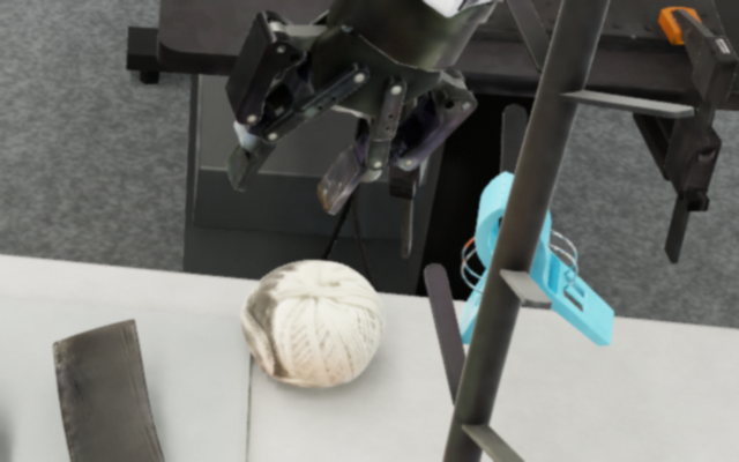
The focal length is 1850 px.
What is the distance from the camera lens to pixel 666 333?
1265 mm

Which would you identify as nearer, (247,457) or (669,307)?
(247,457)

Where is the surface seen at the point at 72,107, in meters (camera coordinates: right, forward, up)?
(-0.416, 2.591, 0.172)

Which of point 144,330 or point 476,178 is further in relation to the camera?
point 476,178

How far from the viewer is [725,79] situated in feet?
4.468

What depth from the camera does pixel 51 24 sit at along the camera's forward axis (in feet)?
8.981

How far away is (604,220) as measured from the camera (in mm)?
2551

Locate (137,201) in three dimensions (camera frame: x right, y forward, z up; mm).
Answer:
(-307, 2454, 39)

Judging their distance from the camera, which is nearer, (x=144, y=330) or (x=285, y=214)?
(x=144, y=330)

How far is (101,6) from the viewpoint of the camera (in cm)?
279.0

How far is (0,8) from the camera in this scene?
275.2 centimetres

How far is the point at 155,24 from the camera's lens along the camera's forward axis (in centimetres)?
277.2

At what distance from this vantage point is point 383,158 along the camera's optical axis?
1046mm

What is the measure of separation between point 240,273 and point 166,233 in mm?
214

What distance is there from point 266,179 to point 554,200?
0.504 meters

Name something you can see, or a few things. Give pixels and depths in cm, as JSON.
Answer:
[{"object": "twine ball", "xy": [325, 343], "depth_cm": 113.7}, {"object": "dark stand", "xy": [574, 54], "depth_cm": 78.2}]

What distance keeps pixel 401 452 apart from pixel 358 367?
0.059m

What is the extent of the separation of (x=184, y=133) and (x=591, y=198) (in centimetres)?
57.6
